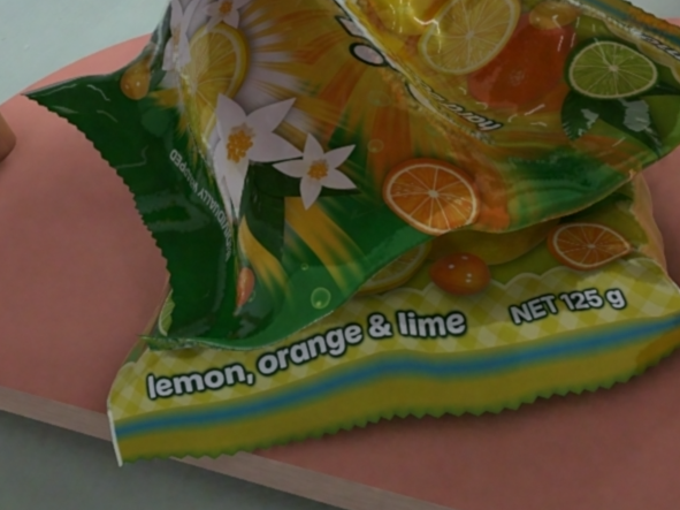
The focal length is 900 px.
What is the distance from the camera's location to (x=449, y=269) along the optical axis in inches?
7.87

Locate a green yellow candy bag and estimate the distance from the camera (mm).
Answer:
[320,161], 170 mm

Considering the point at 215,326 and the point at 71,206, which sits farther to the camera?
the point at 71,206

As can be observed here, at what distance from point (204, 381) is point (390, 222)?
0.236 feet

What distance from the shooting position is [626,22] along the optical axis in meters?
0.213

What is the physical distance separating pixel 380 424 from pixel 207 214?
62 millimetres

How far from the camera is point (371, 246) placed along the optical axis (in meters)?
0.159

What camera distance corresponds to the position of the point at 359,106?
177 millimetres

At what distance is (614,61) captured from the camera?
0.196 metres

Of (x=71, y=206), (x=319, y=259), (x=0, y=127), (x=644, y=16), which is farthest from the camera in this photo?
(x=0, y=127)

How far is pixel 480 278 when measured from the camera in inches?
7.78

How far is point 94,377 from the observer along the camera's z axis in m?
0.243

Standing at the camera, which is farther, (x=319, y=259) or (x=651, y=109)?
(x=651, y=109)

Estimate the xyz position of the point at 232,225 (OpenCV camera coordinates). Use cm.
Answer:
(-2.1, -0.6, 17.7)

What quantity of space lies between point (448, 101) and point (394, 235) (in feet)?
0.219

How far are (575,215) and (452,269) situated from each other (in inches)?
1.21

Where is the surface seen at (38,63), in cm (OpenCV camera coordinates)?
(-15.2, -9.6, 46.0)

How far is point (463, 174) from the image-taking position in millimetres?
166
